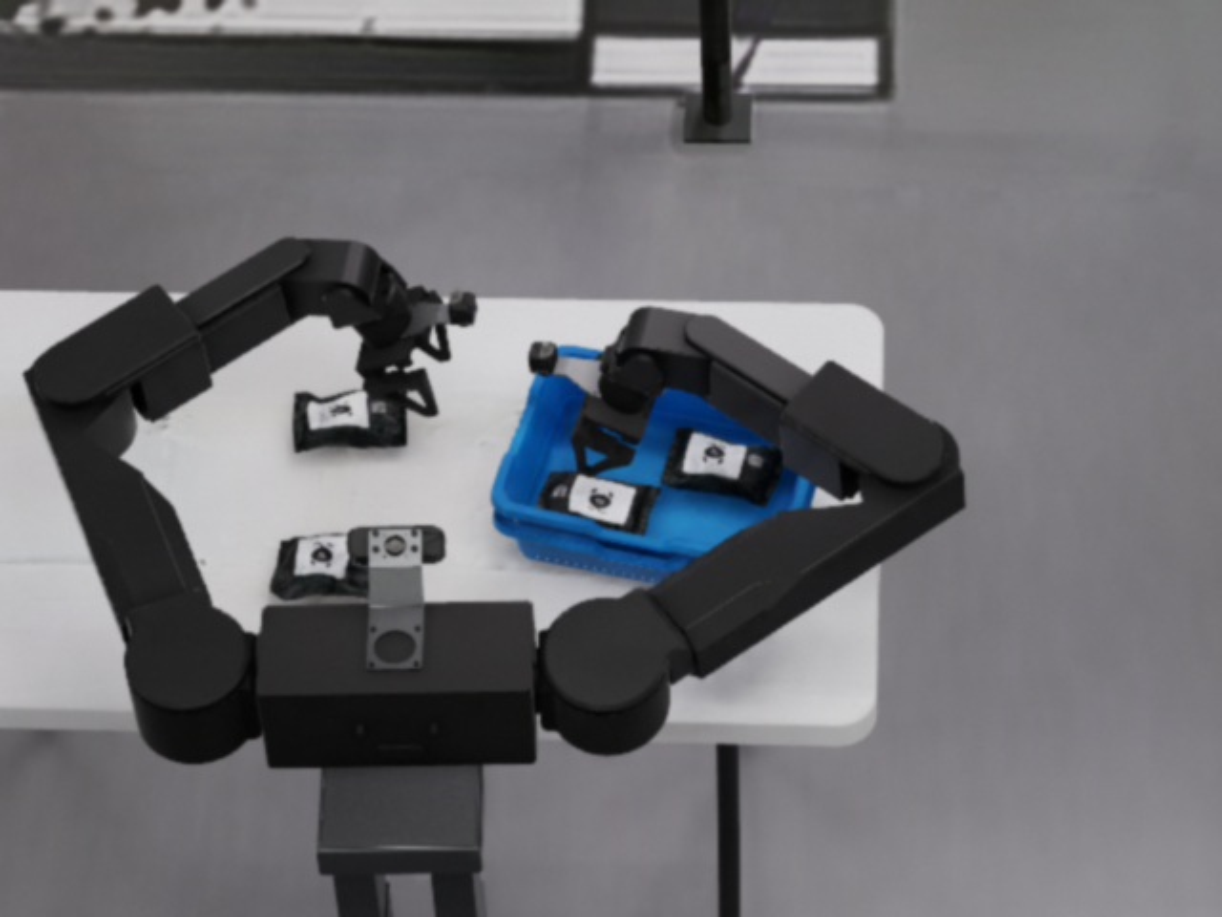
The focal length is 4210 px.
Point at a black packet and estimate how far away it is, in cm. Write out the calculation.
Pixel: (335, 428)
Edges: (292, 422), (406, 418)
Size in the image = √((406 - 292)² + (422 - 418)²) = 114 px
True size ≈ 12.5 cm
Depth = focal length × true size / size in the image = 4210 × 12.5 / 114 = 461.6 cm
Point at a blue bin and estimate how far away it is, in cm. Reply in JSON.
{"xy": [653, 572], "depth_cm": 440.6}
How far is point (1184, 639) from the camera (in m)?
5.306
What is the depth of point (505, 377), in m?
4.636
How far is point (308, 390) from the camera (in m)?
4.632
